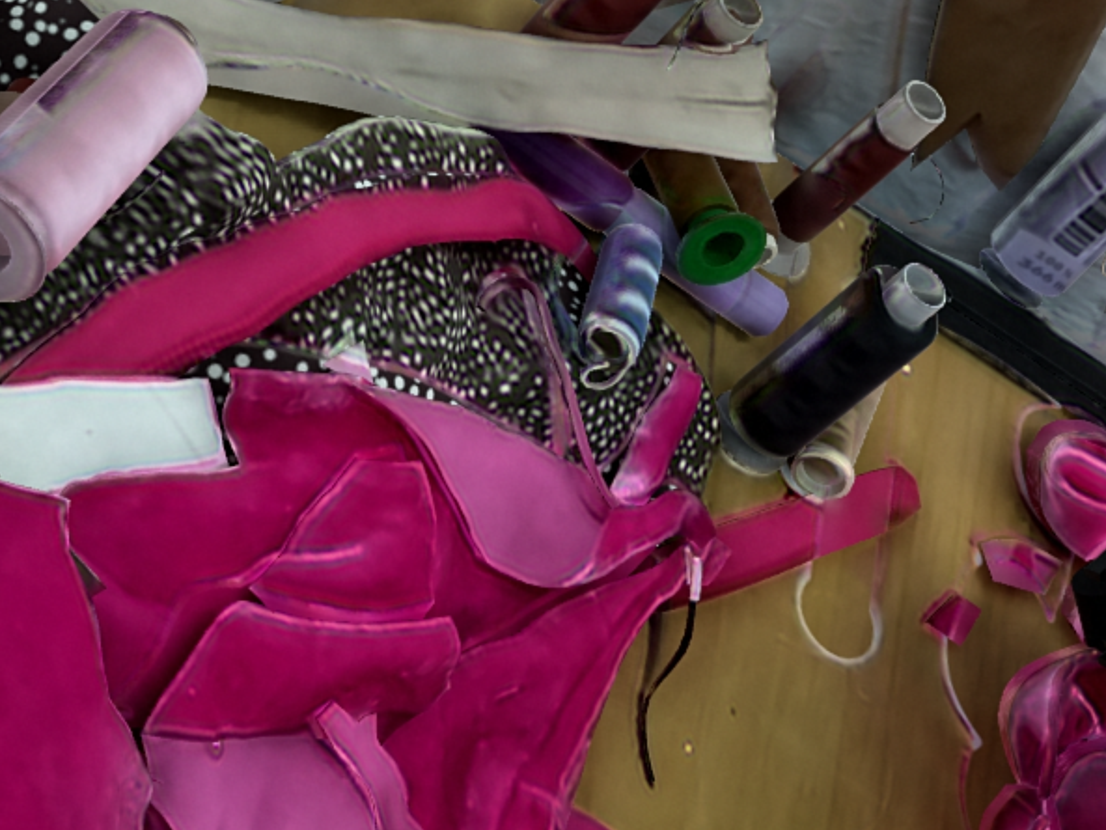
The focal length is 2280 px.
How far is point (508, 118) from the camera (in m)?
0.494
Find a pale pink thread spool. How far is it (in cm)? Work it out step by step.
Pixel: (2, 226)
Endpoints: (15, 102), (120, 195)
Apparent size = √((120 − 15)² + (195 − 102)²) = 140 px
True size ≈ 2.3 cm
Distance = focal length × true size ÷ apparent size = 2280 × 2.3 ÷ 140 = 37.5 cm
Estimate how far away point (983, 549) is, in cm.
54.7
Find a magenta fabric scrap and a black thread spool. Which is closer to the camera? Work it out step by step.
Magenta fabric scrap: at (403, 676), depth ≈ 40.4 cm
Black thread spool: at (864, 340), depth ≈ 48.4 cm
Comparison: 40.4 < 48.4
Closer: magenta fabric scrap
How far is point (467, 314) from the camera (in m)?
0.467
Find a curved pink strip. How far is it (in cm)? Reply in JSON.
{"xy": [196, 316], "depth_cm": 40.7}
